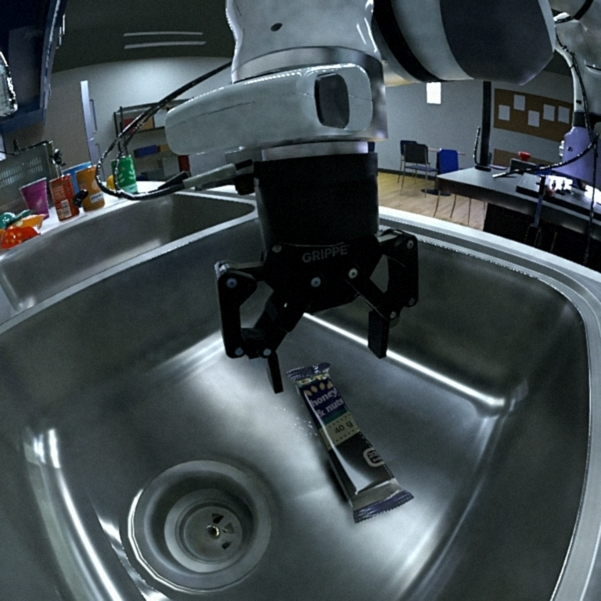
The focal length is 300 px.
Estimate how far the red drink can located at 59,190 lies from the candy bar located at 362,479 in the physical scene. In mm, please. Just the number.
739
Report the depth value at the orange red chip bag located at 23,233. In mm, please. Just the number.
438
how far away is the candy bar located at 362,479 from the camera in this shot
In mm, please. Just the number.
185
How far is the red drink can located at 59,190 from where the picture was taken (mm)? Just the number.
471
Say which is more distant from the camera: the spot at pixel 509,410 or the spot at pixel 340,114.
spot at pixel 509,410
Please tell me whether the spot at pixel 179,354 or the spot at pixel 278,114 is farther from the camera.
spot at pixel 179,354
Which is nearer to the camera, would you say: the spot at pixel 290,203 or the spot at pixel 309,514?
spot at pixel 290,203
